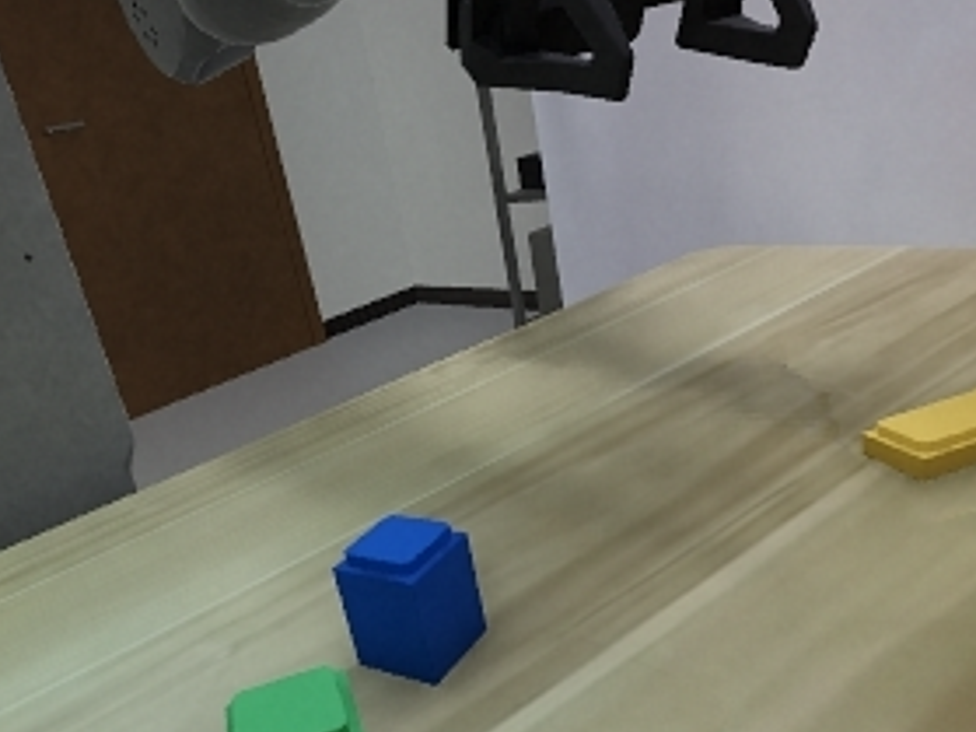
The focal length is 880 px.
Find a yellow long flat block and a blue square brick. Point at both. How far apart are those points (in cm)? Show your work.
Yellow long flat block: at (953, 425), depth ≈ 32.8 cm
Blue square brick: at (404, 562), depth ≈ 26.3 cm
Offset in the image plane ≈ 21.0 cm
Depth offset = 32.8 - 26.3 = 6.5 cm
Straight-line distance = sqrt(offset in the image plane^2 + depth offset^2) = sqrt(21.0^2 + 6.5^2) = 22.0 cm
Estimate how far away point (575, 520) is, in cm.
35.4
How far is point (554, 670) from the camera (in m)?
0.271
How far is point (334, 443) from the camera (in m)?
0.492
